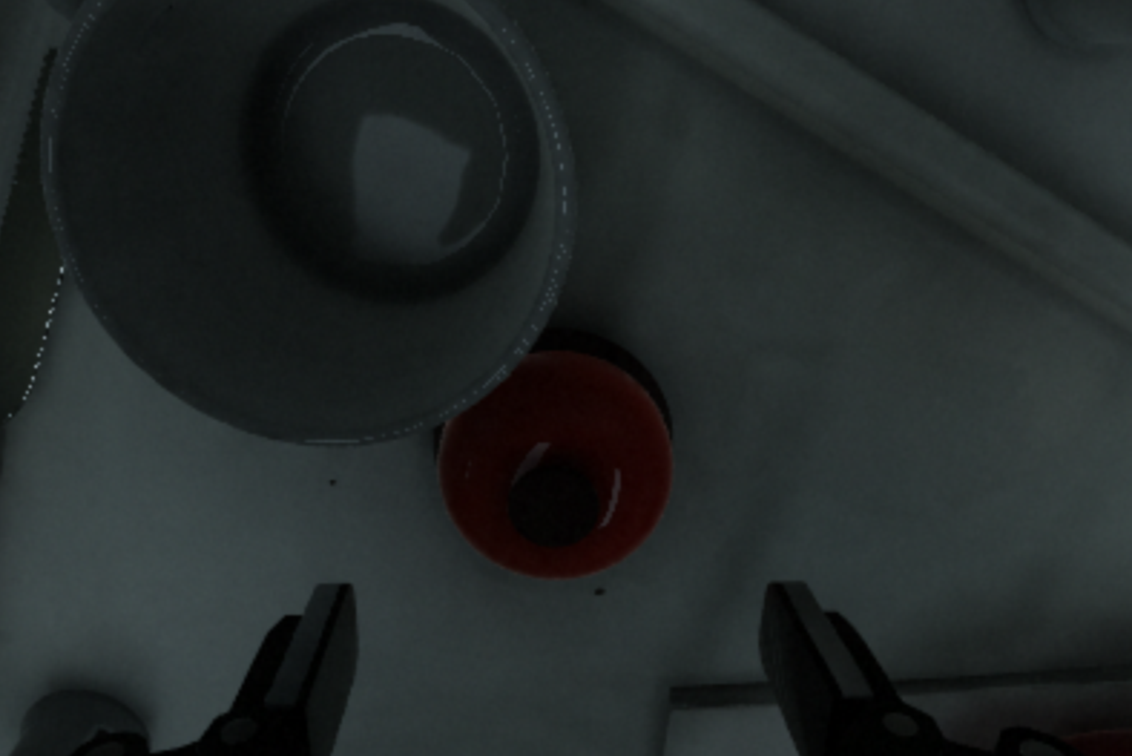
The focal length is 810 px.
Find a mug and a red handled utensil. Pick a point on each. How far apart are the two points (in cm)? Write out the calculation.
Mug: pixel (346, 176), depth ~ 20.5 cm
Red handled utensil: pixel (7, 337), depth ~ 22.6 cm
Difference in the image plane ~ 10.6 cm
Depth difference = 22.6 - 20.5 = 2.1 cm
Distance = sqrt(difference in the image plane**2 + depth difference**2) = sqrt(10.6**2 + 2.1**2) = 10.8 cm
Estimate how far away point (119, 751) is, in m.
0.118
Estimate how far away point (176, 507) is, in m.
0.252
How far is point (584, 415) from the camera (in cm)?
20.2
